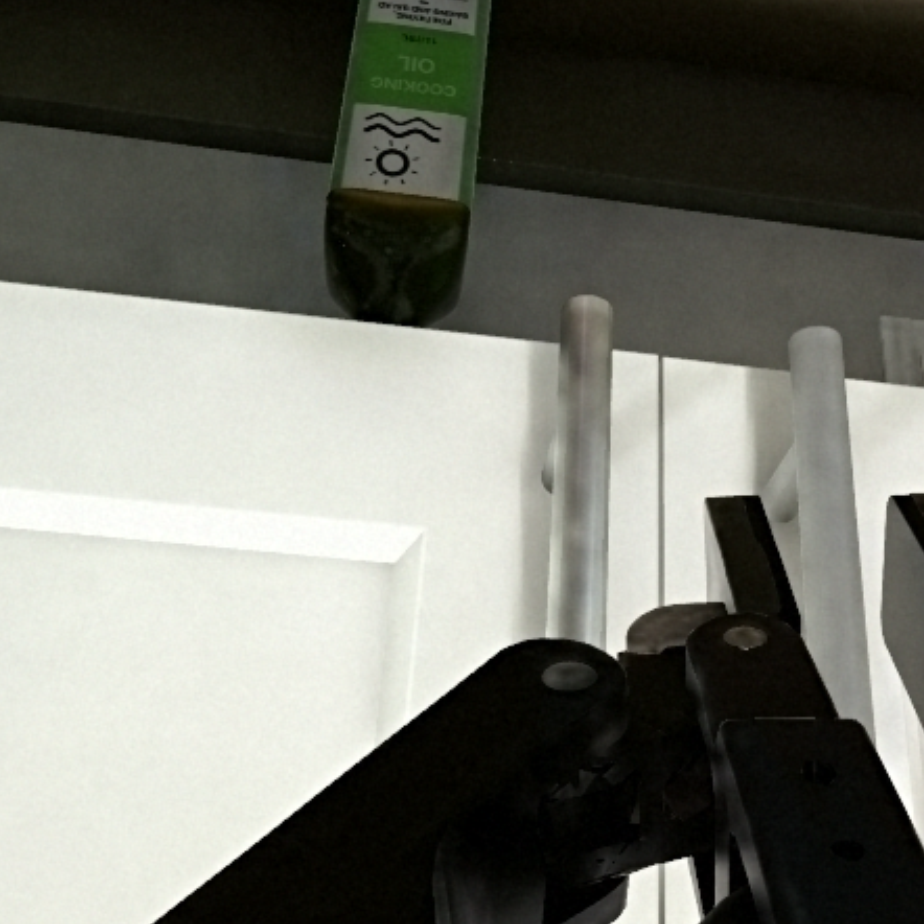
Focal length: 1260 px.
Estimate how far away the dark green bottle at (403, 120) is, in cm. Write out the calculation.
Real span ≈ 7.1 cm
Opposite edges: (340, 113), (478, 129)
Apparent span = √((478 − 340)² + (129 − 113)²) = 139 px
Depth = focal length × real span ÷ apparent span = 1260 × 7.1 ÷ 139 = 64.4 cm
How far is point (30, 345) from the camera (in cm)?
29.4
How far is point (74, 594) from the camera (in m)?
0.275
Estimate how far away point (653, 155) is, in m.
0.777
